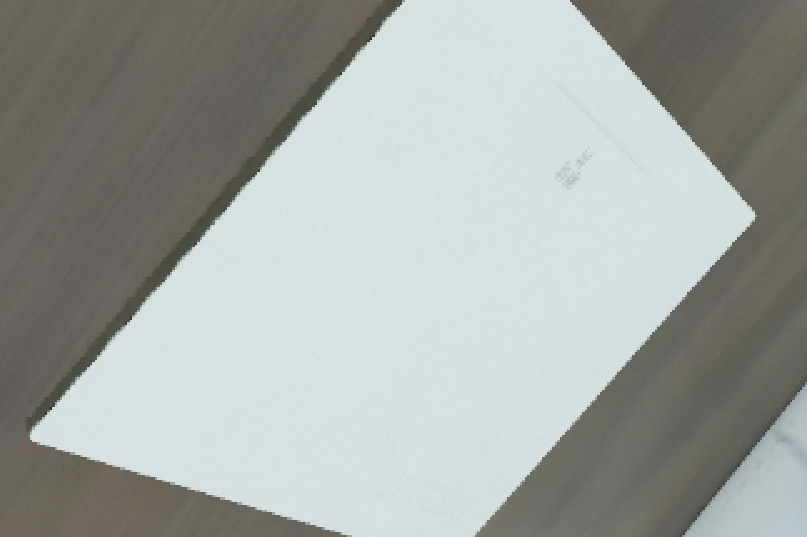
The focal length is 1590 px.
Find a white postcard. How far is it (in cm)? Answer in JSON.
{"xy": [293, 393], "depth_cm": 24.5}
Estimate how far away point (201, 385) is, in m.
0.229
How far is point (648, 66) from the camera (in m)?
0.259
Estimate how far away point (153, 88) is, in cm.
19.1
